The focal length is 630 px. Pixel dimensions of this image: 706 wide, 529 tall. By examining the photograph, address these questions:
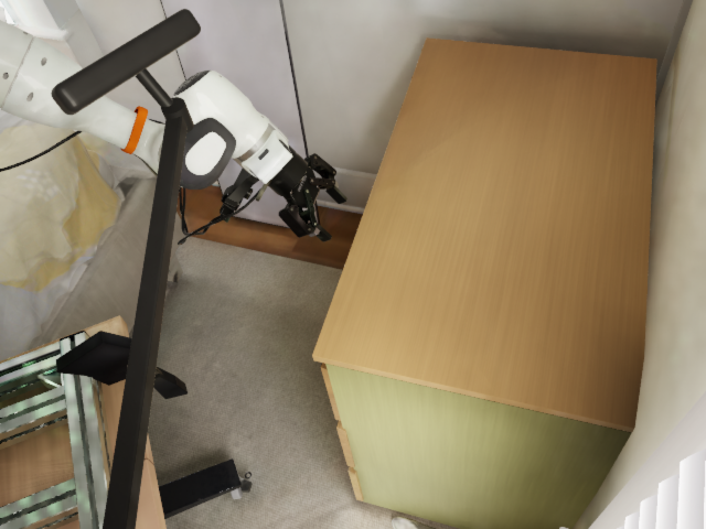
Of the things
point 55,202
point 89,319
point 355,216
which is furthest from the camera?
point 355,216

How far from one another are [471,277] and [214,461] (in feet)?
3.20

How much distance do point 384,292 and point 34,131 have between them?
956 millimetres

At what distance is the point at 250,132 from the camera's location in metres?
0.99

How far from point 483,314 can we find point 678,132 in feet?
1.54

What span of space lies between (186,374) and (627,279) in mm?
1268

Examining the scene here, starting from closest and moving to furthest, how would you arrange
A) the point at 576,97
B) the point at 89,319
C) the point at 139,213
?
the point at 576,97, the point at 89,319, the point at 139,213

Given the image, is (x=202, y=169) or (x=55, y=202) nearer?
(x=202, y=169)

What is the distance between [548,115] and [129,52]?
847mm

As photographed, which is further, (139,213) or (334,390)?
(139,213)

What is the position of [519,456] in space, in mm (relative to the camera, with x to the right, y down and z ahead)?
(277, 322, 1060)

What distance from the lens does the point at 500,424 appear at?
3.221ft

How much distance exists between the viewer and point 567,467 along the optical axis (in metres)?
1.04

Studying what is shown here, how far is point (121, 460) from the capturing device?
47.8cm

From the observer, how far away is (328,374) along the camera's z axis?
1021 millimetres

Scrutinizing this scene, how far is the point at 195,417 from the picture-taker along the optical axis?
1746mm

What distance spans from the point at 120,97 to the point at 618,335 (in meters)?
1.77

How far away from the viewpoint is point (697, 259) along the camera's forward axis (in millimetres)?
714

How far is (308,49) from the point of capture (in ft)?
5.50

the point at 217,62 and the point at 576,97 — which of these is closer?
the point at 576,97

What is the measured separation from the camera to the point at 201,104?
3.108 feet

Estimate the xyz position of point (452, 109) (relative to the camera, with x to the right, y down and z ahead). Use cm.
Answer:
(19.9, -30.9, 126.3)

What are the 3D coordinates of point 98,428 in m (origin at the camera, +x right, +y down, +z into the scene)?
(-0.348, 0.224, 0.869)
